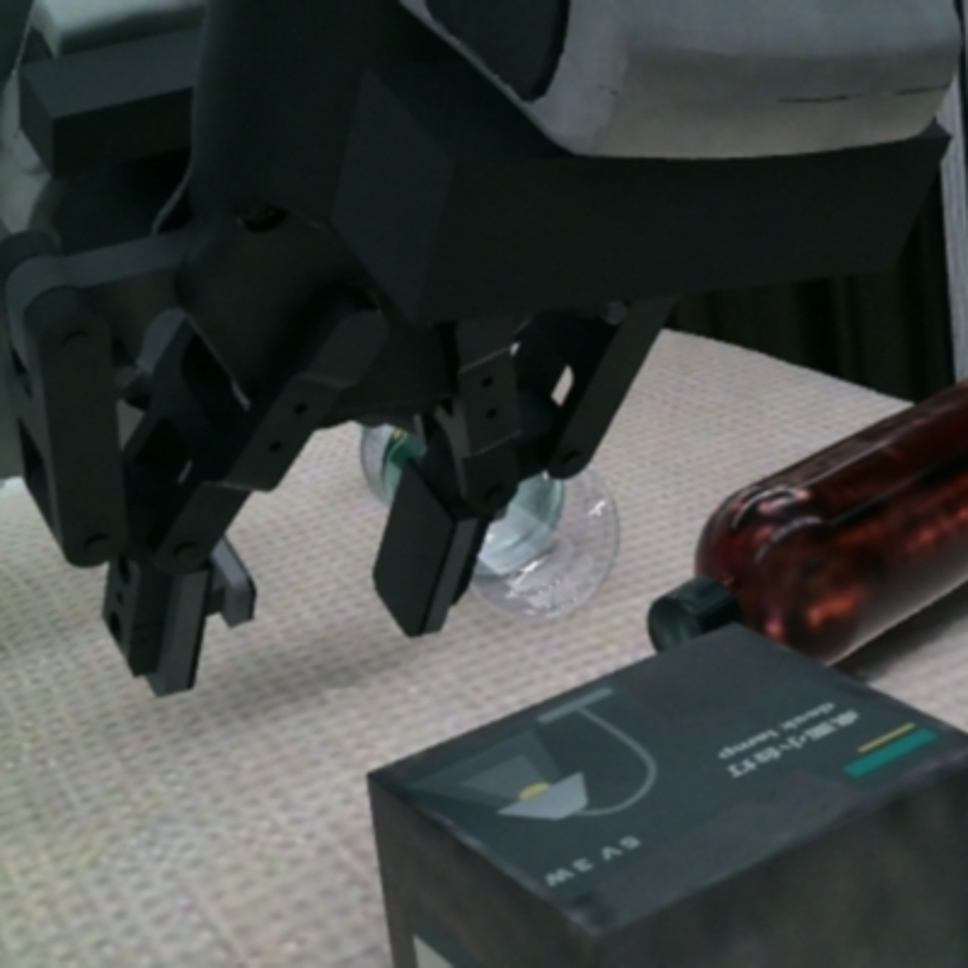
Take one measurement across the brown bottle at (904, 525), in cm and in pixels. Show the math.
Actual span: about 6.4 cm
Edges: (848, 435), (946, 593)
Span in pixels = sqrt((946 - 848)^2 + (593 - 435)^2) = 186 px
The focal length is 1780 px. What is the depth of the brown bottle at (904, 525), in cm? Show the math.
Distance from the camera = focal length * actual span / span in pixels = 1780 * 6.4 / 186 = 61.2 cm
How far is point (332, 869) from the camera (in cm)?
52.3
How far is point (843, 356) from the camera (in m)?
1.218
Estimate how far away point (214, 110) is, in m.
0.293
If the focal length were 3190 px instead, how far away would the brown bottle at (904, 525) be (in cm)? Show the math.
Distance from the camera = focal length * actual span / span in pixels = 3190 * 6.4 / 186 = 109.8 cm
